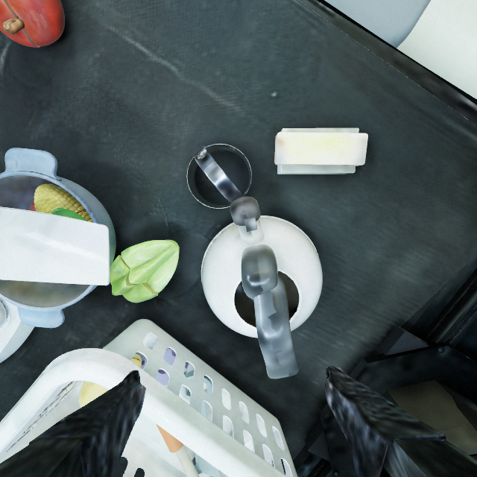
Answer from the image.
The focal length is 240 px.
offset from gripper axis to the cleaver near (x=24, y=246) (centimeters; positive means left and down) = (14.9, -0.8)
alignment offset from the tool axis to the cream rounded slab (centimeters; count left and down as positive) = (-6.9, -7.6)
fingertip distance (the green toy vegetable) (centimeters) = 18.4
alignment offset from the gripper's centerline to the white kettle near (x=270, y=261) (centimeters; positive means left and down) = (-2.0, -1.1)
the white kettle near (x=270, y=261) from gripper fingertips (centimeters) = 7.1
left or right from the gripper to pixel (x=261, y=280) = right
